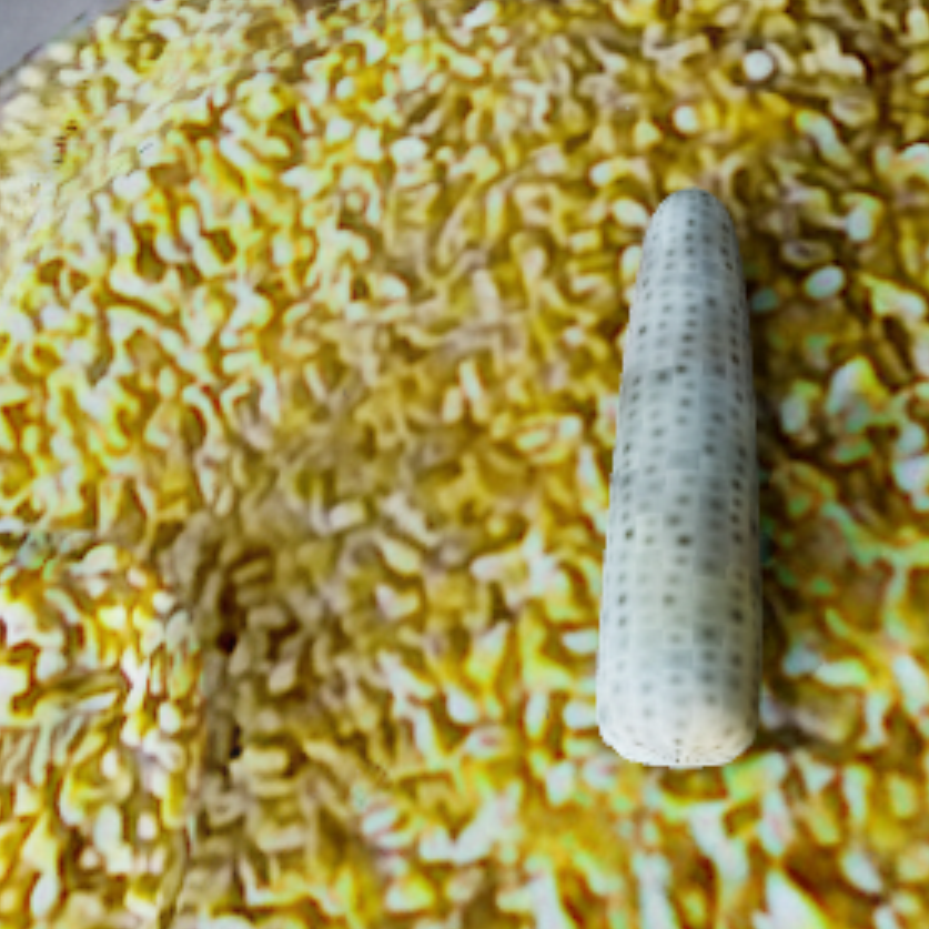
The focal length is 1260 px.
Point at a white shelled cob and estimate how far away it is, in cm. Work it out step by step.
Position in the image: (677, 537)
Endpoints: (612, 476), (758, 476)
Apparent size = 758 - 612 = 146 px
Real size ~ 3.1 cm
Distance = focal length * real size / apparent size = 1260 * 3.1 / 146 = 26.8 cm
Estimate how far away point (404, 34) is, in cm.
40.1
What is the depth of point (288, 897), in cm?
29.9
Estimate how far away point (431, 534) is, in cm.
31.9
